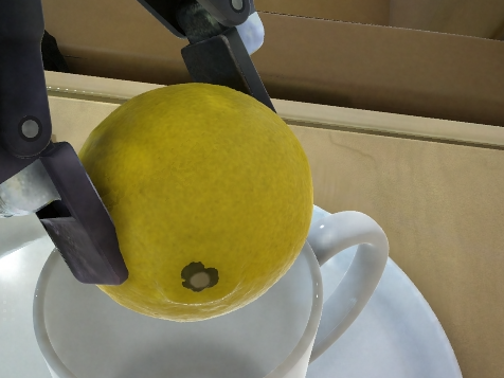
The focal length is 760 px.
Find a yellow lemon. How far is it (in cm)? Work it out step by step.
Position in the image: (190, 183)
Edge pixels: (182, 83), (216, 316)
Size in the image = sqrt((216 - 182)**2 + (316 - 83)**2) = 235 px
Actual size ~ 6.2 cm
Distance = focal length * actual size / size in the image = 760 * 6.2 / 235 = 20.1 cm
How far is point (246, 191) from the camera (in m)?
0.187
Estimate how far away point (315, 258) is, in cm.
25.5
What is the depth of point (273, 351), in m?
0.303
